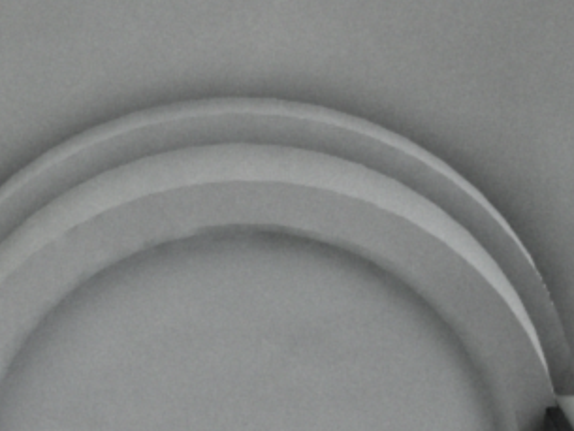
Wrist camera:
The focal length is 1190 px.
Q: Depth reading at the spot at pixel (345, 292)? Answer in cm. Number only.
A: 14.1
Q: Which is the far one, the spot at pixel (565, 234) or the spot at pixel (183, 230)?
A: spot at pixel (565, 234)
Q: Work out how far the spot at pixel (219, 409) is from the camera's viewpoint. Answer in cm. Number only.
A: 14.4
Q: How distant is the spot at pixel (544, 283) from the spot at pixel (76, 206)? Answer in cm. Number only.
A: 6.3
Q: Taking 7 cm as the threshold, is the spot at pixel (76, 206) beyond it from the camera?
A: Yep.
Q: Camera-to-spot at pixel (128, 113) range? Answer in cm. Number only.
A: 14.6
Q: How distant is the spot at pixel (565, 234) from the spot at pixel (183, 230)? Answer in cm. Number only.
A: 5.3
